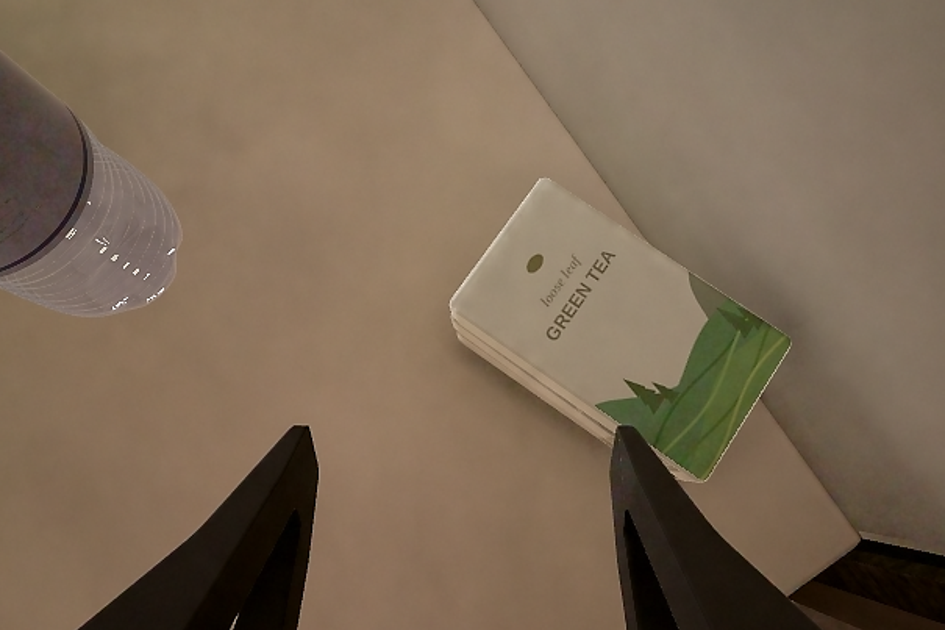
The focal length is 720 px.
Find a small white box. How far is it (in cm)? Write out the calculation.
Position in the image: (589, 283)
Edge pixels: (490, 245), (747, 416)
Apparent size = sqrt((747 - 490)**2 + (416 - 245)**2) = 309 px
Real size ~ 9.9 cm
Distance = focal length * real size / apparent size = 720 * 9.9 / 309 = 23.1 cm
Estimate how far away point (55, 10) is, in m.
0.343
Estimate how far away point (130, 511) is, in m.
0.292
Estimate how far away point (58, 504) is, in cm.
29.3
